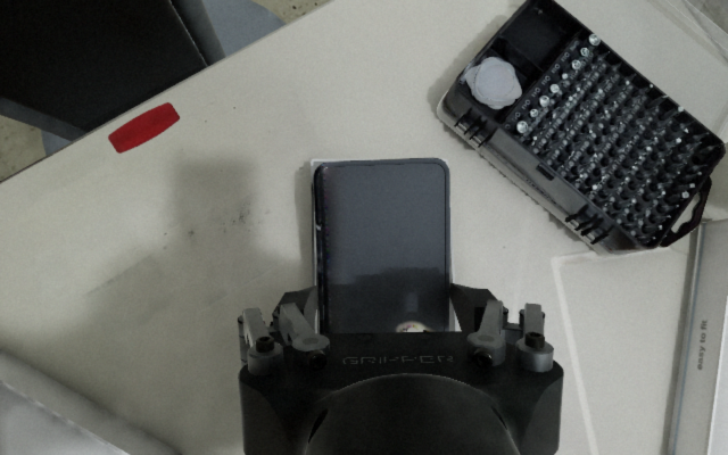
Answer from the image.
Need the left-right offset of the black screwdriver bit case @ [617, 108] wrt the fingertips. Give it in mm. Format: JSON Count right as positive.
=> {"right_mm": 151}
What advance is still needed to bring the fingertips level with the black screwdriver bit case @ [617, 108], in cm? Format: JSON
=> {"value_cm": 4.7}
